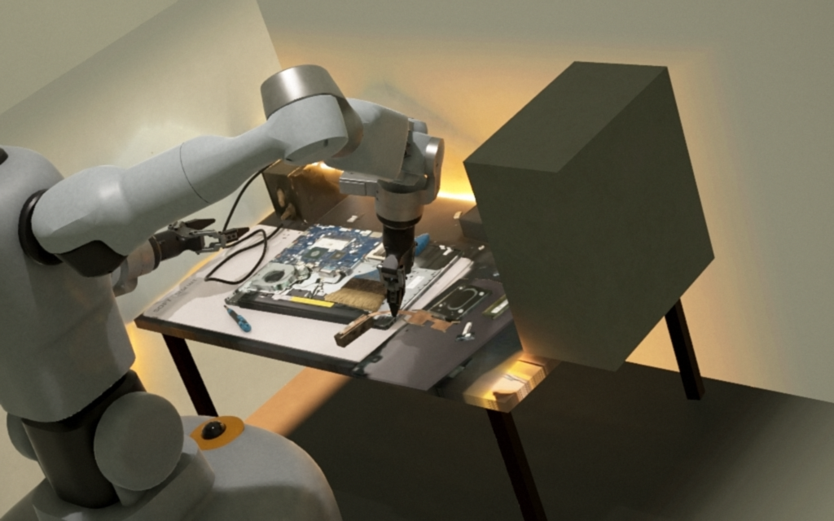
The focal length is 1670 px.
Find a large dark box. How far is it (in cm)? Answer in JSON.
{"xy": [562, 170], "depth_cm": 225.4}
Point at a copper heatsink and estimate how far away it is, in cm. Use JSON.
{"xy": [342, 341], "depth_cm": 256.4}
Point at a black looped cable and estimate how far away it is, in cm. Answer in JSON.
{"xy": [231, 256], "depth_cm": 307.6}
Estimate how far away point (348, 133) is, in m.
2.157
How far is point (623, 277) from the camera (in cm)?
239.4
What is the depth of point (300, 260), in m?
2.966
